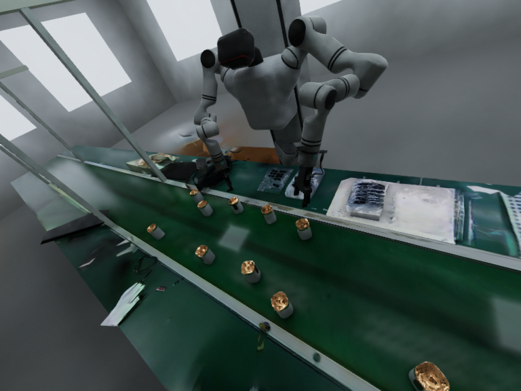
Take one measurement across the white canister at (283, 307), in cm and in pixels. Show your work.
Real size ≈ 8.4 cm
Endpoints: (274, 294), (289, 316)
Apparent size = √((289 - 274)² + (316 - 294)²) = 27 px
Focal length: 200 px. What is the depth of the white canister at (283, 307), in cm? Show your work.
Depth = focal length × real size / apparent size = 200 × 8.4 / 27 = 62.2 cm
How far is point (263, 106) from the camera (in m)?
0.858
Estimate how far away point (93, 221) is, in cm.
135.6
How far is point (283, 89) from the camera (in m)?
0.789
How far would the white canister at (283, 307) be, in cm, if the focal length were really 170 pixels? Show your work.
Depth = focal length × real size / apparent size = 170 × 8.4 / 27 = 52.9 cm
